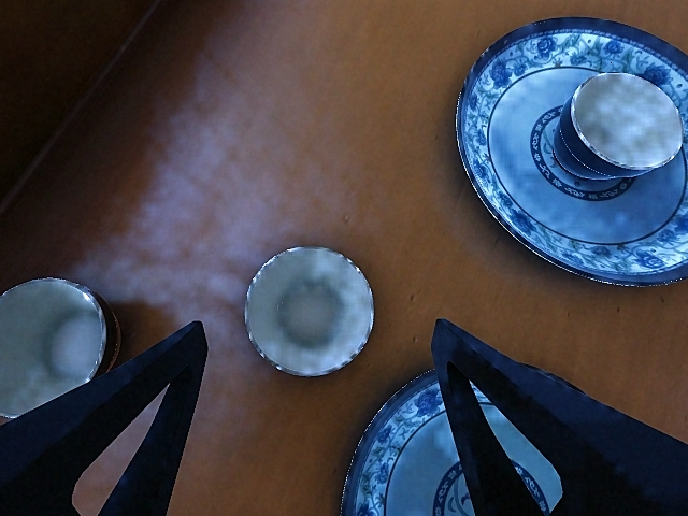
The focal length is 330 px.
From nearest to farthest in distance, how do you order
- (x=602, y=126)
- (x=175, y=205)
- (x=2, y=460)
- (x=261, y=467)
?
(x=2, y=460), (x=261, y=467), (x=175, y=205), (x=602, y=126)

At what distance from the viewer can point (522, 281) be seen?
20.1 centimetres

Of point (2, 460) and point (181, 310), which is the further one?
point (181, 310)

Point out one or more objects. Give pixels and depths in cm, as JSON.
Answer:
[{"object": "cup", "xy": [306, 333], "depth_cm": 17.8}, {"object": "bowl", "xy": [634, 119], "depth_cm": 20.6}]

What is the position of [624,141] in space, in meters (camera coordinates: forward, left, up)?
(0.211, -0.170, 0.071)

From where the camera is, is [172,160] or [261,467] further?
[172,160]

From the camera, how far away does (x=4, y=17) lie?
150 millimetres

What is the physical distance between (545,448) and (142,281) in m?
0.20

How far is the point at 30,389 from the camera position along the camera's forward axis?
0.15m

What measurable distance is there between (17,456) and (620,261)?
25.6 centimetres

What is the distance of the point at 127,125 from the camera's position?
205 mm

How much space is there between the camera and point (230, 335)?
0.18m

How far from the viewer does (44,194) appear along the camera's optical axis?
0.19 meters

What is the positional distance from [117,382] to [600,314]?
237 millimetres

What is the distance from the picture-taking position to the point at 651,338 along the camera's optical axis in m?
0.20

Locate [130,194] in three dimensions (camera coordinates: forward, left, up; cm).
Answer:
(19.4, 13.1, 3.9)

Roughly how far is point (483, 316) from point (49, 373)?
0.23 metres

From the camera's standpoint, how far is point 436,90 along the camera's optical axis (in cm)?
22.9
